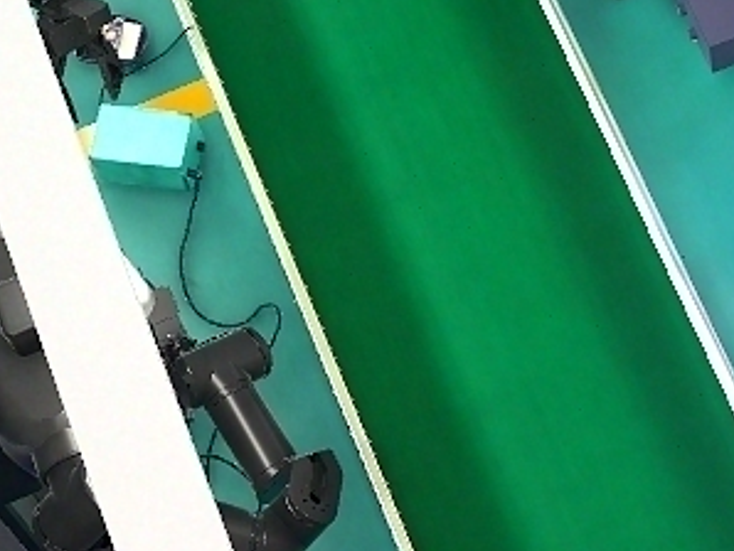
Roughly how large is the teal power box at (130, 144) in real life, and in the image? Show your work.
Physical size ≈ 17.2 cm
Endpoints: (91, 140), (201, 153)
Size in pixels = √((201 - 91)² + (153 - 140)²) = 111 px
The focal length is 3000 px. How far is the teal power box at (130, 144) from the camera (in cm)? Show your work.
Distance from the camera = focal length × physical size / size in pixels = 3000 × 17.2 / 111 = 464.9 cm
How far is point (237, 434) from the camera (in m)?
4.041
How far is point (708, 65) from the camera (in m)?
4.584
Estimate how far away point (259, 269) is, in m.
4.572
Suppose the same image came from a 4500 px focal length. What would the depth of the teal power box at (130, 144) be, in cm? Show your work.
Distance from the camera = focal length × physical size / size in pixels = 4500 × 17.2 / 111 = 697.3 cm
